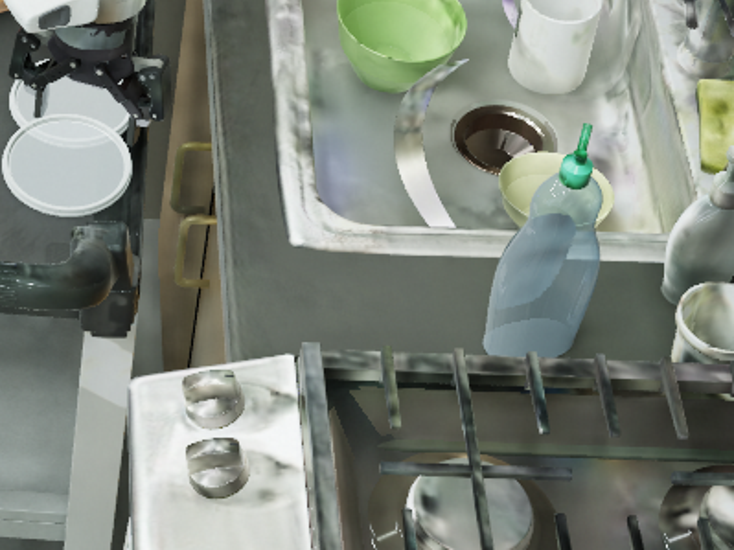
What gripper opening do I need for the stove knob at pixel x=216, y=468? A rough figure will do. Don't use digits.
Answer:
five centimetres
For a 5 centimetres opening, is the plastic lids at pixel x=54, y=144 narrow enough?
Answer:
no
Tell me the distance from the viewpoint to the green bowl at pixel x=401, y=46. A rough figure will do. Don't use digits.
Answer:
two hundred fifty-seven centimetres
